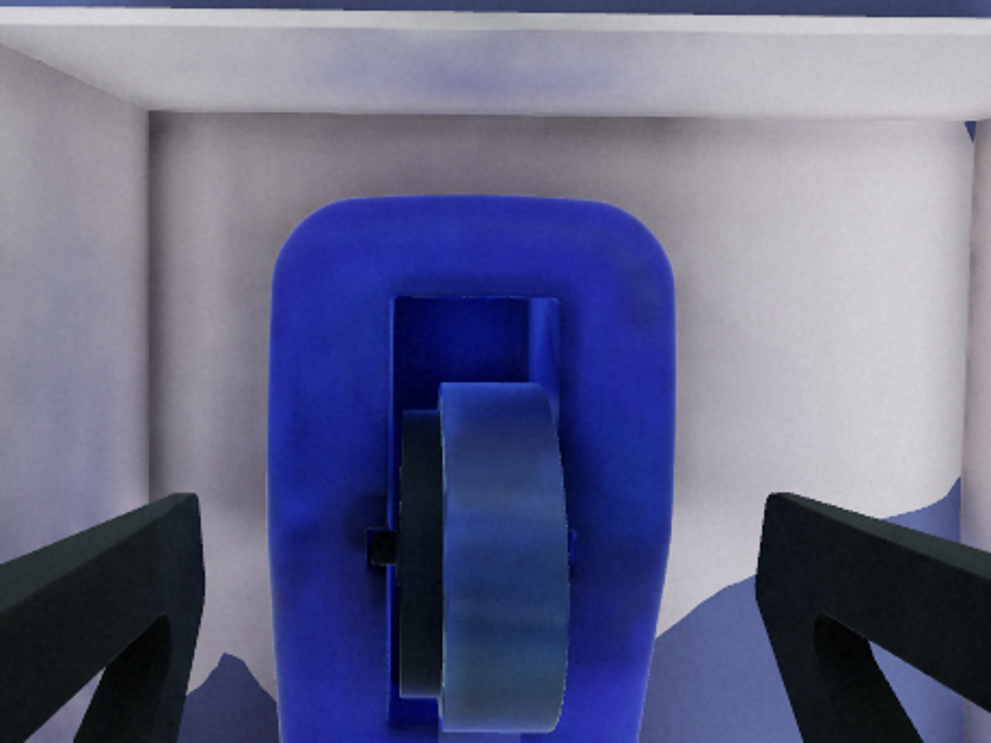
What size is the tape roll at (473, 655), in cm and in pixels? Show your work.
Real span ~ 3.8 cm
Edges: (470, 382), (470, 731)
Span in the image = 731 - 382 = 349 px
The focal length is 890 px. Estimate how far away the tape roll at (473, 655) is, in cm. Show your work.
Distance from the camera = focal length * real span / span in the image = 890 * 3.8 / 349 = 9.7 cm
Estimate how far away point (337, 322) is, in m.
0.11
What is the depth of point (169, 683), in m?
0.09
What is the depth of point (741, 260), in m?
0.16
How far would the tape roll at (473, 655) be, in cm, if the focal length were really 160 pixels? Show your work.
Distance from the camera = focal length * real span / span in the image = 160 * 3.8 / 349 = 1.7 cm
